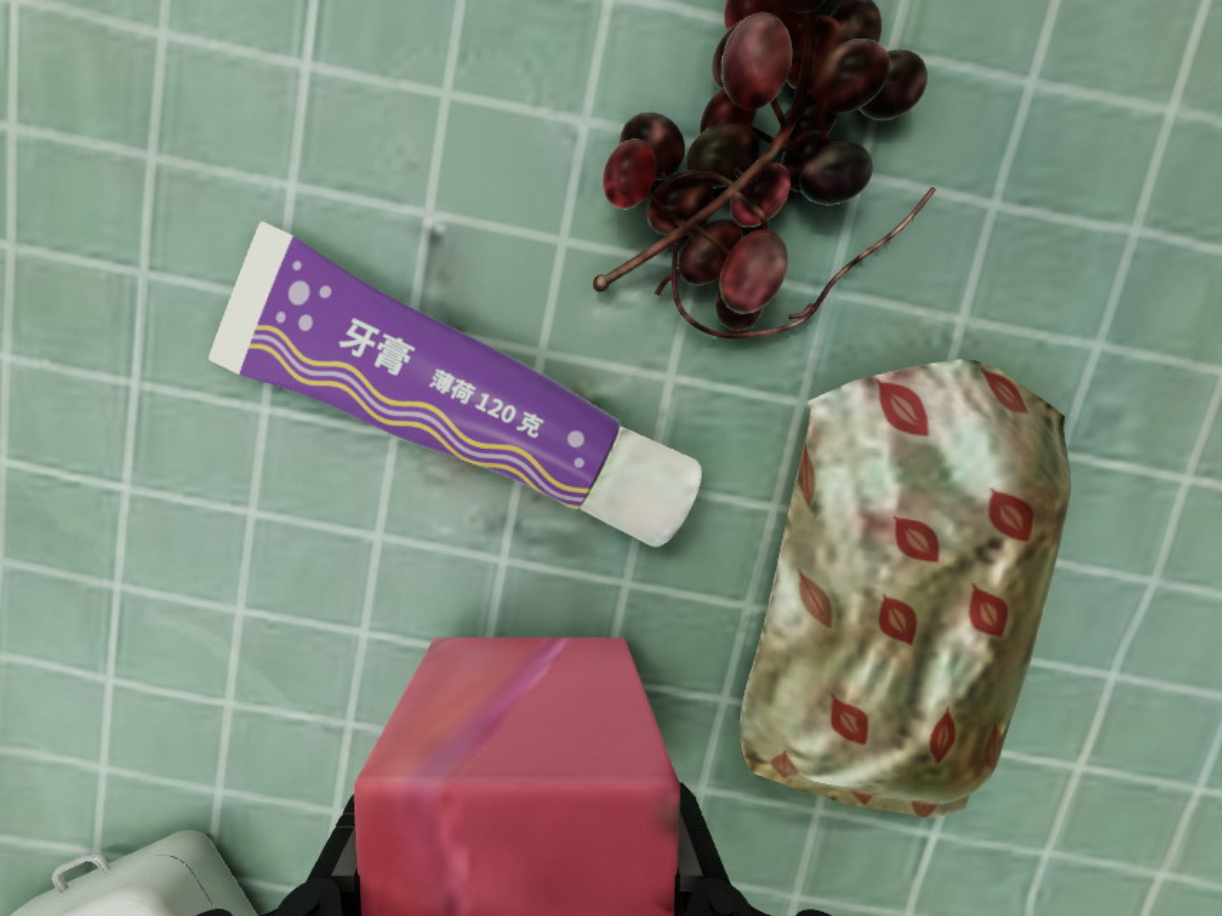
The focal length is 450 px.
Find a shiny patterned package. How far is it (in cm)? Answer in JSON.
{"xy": [899, 695], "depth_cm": 14.4}
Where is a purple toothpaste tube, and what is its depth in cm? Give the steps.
Location: (535, 425)
Edges: (390, 432), (442, 323)
Size in the image = √((442 - 390)² + (432 - 323)²) = 121 px
Physical size ≈ 4.0 cm
Distance = focal length × physical size / size in the image = 450 × 4.0 / 121 = 14.9 cm
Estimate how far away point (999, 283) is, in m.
0.160
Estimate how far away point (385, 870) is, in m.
0.099
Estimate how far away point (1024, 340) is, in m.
0.161
